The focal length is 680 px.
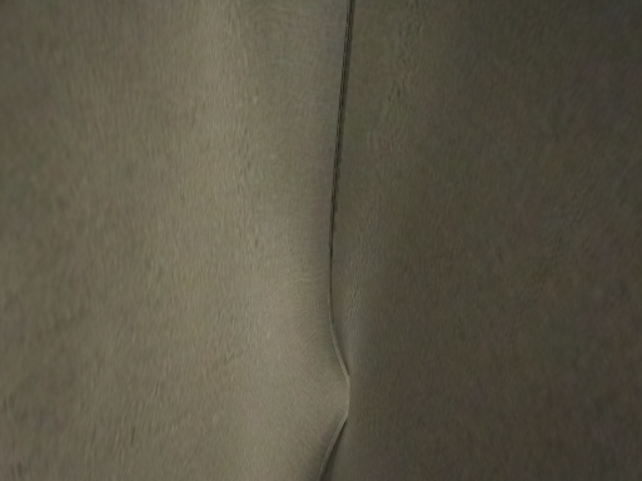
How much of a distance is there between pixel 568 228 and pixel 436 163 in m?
0.086

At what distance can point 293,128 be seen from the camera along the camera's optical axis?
32.4 cm

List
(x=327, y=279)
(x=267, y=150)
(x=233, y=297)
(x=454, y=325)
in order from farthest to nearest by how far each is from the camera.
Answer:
(x=327, y=279) > (x=267, y=150) > (x=233, y=297) > (x=454, y=325)

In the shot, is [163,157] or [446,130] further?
[446,130]

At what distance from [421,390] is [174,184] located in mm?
121

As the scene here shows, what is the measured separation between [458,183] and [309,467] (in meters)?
0.225

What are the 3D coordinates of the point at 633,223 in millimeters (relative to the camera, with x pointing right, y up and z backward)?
(65, 3, -141)

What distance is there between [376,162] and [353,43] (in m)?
0.054

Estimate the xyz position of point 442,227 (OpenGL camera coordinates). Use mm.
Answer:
(43, 5, -240)

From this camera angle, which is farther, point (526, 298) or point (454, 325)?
point (454, 325)

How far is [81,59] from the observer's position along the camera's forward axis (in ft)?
0.468

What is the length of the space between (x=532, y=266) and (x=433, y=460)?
0.101 m

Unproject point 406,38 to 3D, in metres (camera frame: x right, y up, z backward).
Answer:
(0.035, 0.082, -0.279)

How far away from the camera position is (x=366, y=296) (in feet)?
1.046

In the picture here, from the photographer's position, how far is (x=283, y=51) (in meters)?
0.309

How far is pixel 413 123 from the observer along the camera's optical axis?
0.271 metres

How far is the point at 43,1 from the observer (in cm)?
12.5

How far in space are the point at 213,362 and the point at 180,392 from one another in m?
0.040

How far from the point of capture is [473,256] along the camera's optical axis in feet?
0.713

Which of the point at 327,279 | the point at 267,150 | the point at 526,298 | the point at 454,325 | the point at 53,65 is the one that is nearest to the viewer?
the point at 53,65

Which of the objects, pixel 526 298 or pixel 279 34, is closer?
pixel 526 298

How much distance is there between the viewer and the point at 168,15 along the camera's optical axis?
19.6 centimetres

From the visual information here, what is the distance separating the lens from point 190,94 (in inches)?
8.75
